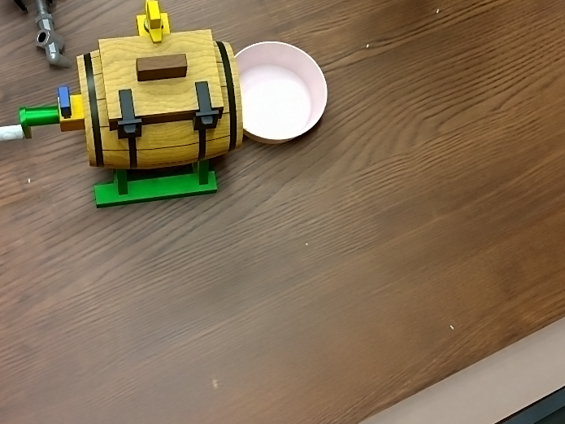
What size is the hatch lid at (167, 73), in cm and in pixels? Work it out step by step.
Actual span ≈ 10.9 cm
Edge pixels: (103, 80), (217, 68)
Apparent span = √((217 − 103)² + (80 − 68)²) = 115 px
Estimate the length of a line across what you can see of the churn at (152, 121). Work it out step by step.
Actual span ≈ 15.2 cm
Edge pixels: (85, 130), (242, 111)
Apparent span = √((242 − 85)² + (130 − 111)²) = 158 px
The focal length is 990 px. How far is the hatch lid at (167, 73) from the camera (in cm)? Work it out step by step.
Depth = focal length × actual span ÷ apparent span = 990 × 10.9 ÷ 115 = 93.8 cm
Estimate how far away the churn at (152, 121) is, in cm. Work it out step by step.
Depth = focal length × actual span ÷ apparent span = 990 × 15.2 ÷ 158 = 95.2 cm
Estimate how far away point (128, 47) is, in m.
0.94
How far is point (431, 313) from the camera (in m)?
1.10
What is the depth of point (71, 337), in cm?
102.8
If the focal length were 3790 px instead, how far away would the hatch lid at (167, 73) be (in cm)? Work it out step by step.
Depth = focal length × actual span ÷ apparent span = 3790 × 10.9 ÷ 115 = 359.2 cm
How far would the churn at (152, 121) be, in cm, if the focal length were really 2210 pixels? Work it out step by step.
Depth = focal length × actual span ÷ apparent span = 2210 × 15.2 ÷ 158 = 212.6 cm
